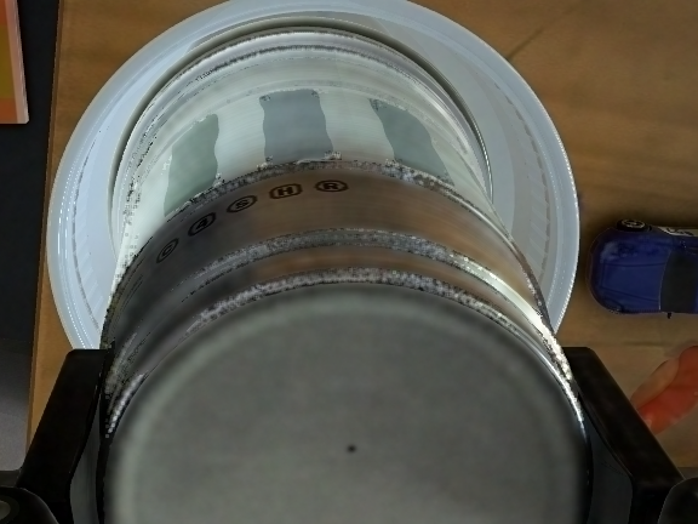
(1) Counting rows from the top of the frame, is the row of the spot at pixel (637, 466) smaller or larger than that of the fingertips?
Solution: larger
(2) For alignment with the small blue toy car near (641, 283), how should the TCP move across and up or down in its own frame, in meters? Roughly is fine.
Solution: 0.13 meters to the right and 0.06 meters down
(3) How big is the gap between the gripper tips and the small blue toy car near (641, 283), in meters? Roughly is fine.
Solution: around 0.22 meters
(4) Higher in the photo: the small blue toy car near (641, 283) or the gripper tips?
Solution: the small blue toy car near (641, 283)
